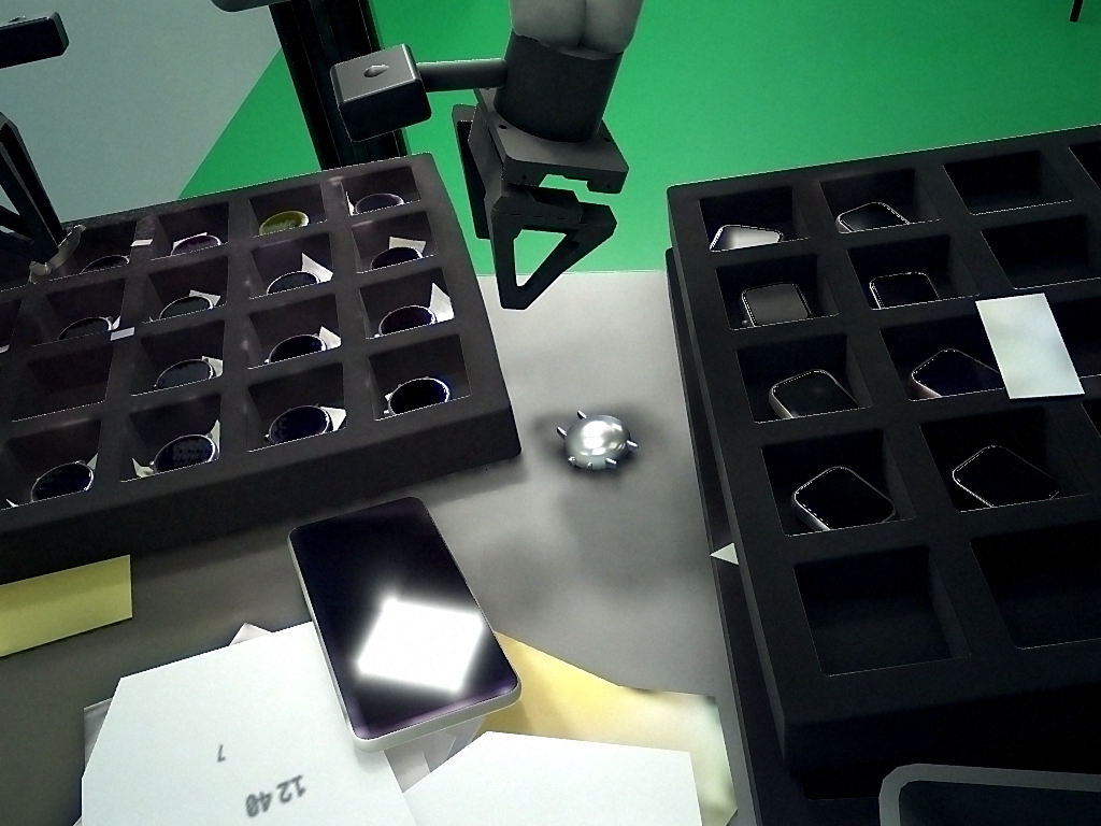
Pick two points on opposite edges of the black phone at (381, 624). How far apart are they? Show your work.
Real size ≈ 8.1 cm
Edges: (320, 645), (474, 594)
Size in pixels = √((474 - 320)² + (645 - 594)²) = 162 px
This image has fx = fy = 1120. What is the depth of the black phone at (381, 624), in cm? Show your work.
Depth = focal length × real size / size in pixels = 1120 × 8.1 / 162 = 56.0 cm
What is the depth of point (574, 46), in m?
0.54
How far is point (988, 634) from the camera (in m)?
0.46
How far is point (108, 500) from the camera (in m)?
0.64
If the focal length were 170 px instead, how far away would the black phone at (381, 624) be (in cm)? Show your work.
Depth = focal length × real size / size in pixels = 170 × 8.1 / 162 = 8.5 cm
